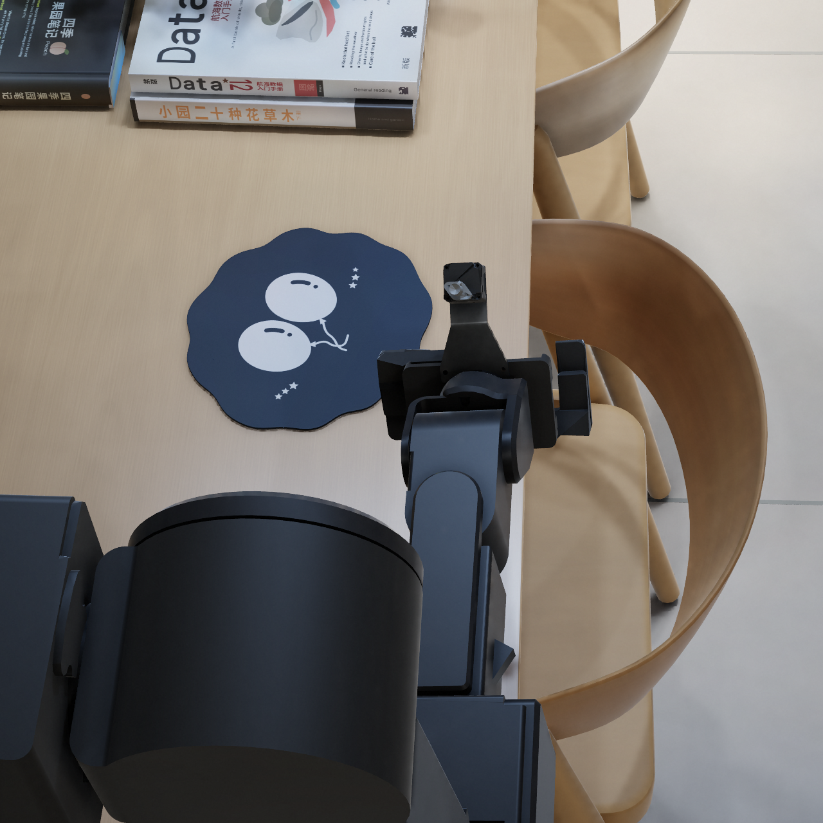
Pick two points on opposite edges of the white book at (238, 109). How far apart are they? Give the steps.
Physical span ≈ 26.3 cm
Edge pixels: (131, 106), (415, 115)
Apparent span = √((415 − 131)² + (115 − 106)²) = 284 px
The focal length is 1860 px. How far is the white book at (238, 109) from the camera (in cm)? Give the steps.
Distance = focal length × physical span / apparent span = 1860 × 26.3 / 284 = 172.2 cm
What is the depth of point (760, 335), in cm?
250.0
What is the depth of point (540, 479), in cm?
184.8
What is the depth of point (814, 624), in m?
2.247
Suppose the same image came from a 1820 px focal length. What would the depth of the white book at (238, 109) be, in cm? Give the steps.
Distance = focal length × physical span / apparent span = 1820 × 26.3 / 284 = 168.5 cm
